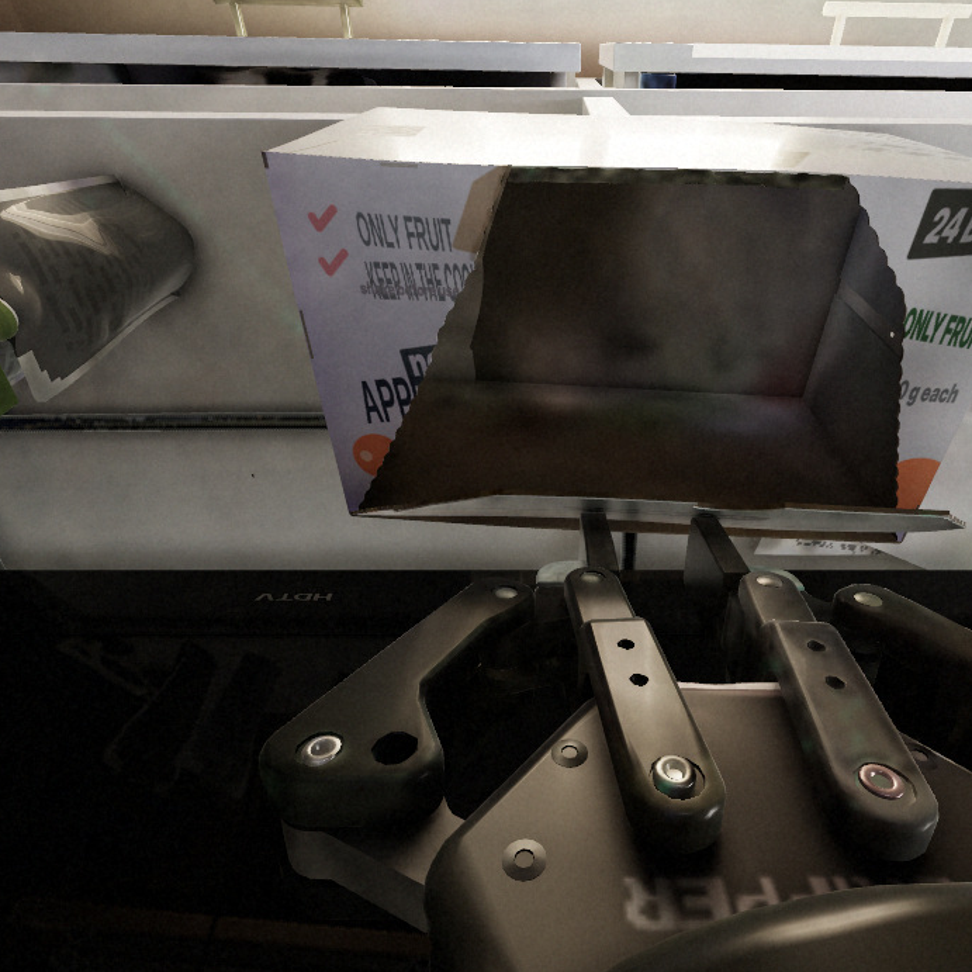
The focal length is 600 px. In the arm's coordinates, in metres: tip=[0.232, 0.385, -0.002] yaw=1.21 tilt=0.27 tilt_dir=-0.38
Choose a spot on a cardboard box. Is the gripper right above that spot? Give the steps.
Cardboard box: pixel (779, 369)
Going straight down, the gripper lands at: (640, 516)
Offset right in the image ≈ 0.106 m
Offset up in the image ≈ -0.033 m (as if seen from straight overhead; perspective puts the point's pixel above the landing spot)
Image right, in the arm's axes = (cos(yaw), sin(yaw)) = (cos(1.21), sin(1.21)) = (0.353, 0.936)
Image up, in the arm's axes = (-sin(yaw), cos(yaw)) = (-0.936, 0.353)
Move = offset right * image right + offset up * image up = 0.106 * (0.353, 0.936) + (-0.033) * (-0.936, 0.353) = (0.068, 0.088) m
Goal = tip + move = (0.232, 0.385) + (0.068, 0.088) = (0.300, 0.473) m
Length of the move = sqrt(0.068^2 + 0.088^2) = 0.111 m
Lined up (within 0.02 m)? 0.111 >= 0.02, so no
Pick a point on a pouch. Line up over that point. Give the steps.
Pouch: pixel (49, 305)
Going straight down, the gripper lands at: (640, 516)
Offset right in the image ≈ -0.235 m
Offset up in the image ≈ 0.022 m
Image right, in the arm's axes = (cos(yaw), sin(yaw)) = (cos(1.21), sin(1.21)) = (0.353, 0.936)
Image up, in the arm's axes = (-sin(yaw), cos(yaw)) = (-0.936, 0.353)
Move = offset right * image right + offset up * image up = -0.235 * (0.353, 0.936) + 0.022 * (-0.936, 0.353) = (-0.104, -0.212) m
Goal = tip + move = (0.232, 0.385) + (-0.104, -0.212) = (0.128, 0.173) m
Length of the move = sqrt((-0.104)^2 + (-0.212)^2) = 0.236 m
Lined up to begin with (within 0.02 m)? 0.236 >= 0.02, so no
